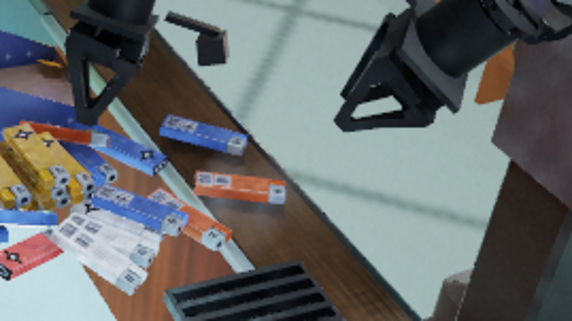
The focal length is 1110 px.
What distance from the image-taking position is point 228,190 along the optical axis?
3.273 ft

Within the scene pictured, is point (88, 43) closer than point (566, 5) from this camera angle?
No

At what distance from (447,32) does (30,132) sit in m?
0.368

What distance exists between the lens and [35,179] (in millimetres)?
928

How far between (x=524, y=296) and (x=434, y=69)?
2.333 feet

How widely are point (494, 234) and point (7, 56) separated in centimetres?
70.8

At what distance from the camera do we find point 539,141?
54.06 inches

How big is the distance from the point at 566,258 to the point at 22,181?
0.758 m

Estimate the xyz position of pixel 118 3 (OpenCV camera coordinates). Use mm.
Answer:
(-142, -134, 940)

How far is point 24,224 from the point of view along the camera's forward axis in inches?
35.26

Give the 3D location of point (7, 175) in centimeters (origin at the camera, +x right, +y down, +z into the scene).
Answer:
(-23.6, 1.2, 92.6)

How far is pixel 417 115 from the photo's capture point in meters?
0.860

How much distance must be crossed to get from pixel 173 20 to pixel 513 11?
0.965ft

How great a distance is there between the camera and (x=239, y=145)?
1054mm

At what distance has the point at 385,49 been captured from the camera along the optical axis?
85.2cm

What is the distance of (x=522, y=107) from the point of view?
1385 mm

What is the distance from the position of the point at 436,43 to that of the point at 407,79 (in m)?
0.035

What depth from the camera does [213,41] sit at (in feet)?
3.137

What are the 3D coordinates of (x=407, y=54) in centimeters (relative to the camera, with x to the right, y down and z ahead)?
(8.7, -7.7, 82.2)
